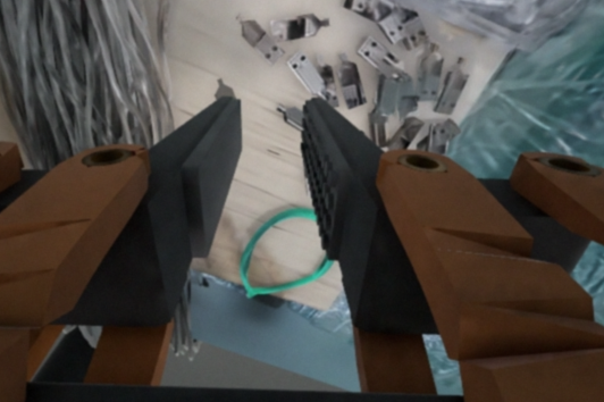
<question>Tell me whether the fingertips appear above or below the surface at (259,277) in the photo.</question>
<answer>Above</answer>
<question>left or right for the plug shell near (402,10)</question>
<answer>Right</answer>
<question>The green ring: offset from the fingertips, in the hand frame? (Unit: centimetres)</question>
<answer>Right: 4.3 cm; down: 14.6 cm; forward: 8.0 cm</answer>
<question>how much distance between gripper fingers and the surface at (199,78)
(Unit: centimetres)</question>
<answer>10.2 cm</answer>
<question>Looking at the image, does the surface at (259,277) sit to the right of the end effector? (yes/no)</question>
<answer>No</answer>
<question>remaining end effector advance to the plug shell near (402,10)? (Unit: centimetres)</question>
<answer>8.0 cm</answer>
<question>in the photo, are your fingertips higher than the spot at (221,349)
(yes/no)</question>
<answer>Yes</answer>
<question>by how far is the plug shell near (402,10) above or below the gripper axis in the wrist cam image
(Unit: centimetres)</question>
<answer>Up: 4.5 cm</answer>
